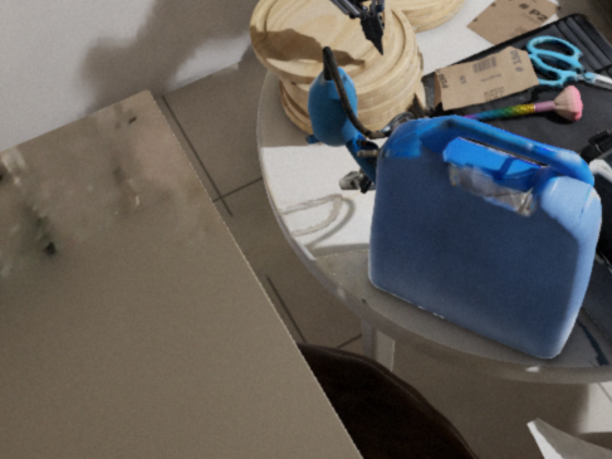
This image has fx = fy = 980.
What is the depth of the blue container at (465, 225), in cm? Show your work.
Physical span ≈ 25.1 cm
Edges: (374, 196), (591, 265)
Span in the image = √((591 - 374)² + (265 - 196)²) = 228 px
Distance from the camera = focal length · physical span / span in the image = 980 · 25.1 / 228 = 107.9 cm
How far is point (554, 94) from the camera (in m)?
1.391
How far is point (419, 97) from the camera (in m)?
1.410
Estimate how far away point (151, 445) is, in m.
0.716
